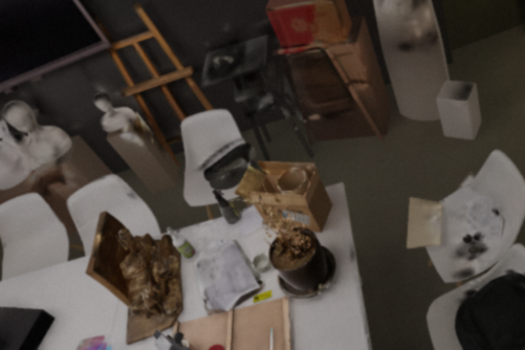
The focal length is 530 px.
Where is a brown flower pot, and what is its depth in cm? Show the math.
Pixel: (296, 266)
Edge pixels: (268, 251), (308, 229)
Size in pixels = sqrt((308 - 268)^2 + (251 - 229)^2) = 46 px
Actual size: about 19.6 cm
Depth = focal length * actual size / size in pixels = 530 * 19.6 / 46 = 225.8 cm
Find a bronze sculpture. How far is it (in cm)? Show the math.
Pixel: (152, 292)
Edge pixels: (103, 211), (170, 327)
Size in pixels = sqrt((170 - 103)^2 + (327 - 211)^2) = 134 px
Actual size: about 64.7 cm
Depth = focal length * actual size / size in pixels = 530 * 64.7 / 134 = 255.9 cm
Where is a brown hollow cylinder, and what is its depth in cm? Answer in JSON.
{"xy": [298, 182], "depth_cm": 254.1}
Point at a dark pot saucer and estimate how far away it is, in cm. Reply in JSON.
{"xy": [328, 257], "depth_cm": 242.6}
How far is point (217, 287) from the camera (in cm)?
248.3
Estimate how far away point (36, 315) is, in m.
2.60
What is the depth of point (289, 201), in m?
2.42
